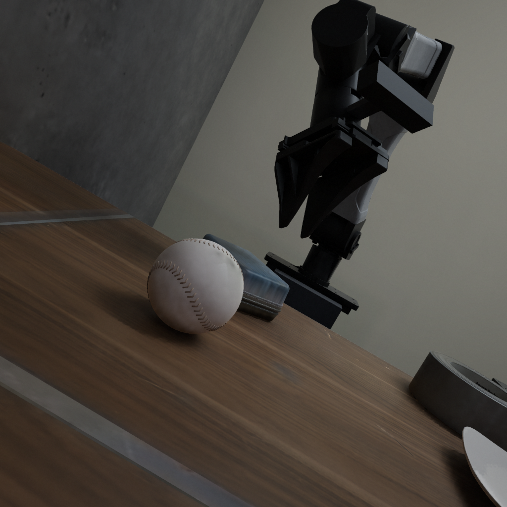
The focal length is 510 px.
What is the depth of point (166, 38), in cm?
105.3
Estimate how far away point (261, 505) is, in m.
0.246
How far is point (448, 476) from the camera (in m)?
0.412
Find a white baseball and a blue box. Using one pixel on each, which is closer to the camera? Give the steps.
White baseball: at (197, 288), depth ≈ 36.6 cm
Blue box: at (260, 307), depth ≈ 55.2 cm
Compare the depths: 36.6 < 55.2
Answer: white baseball
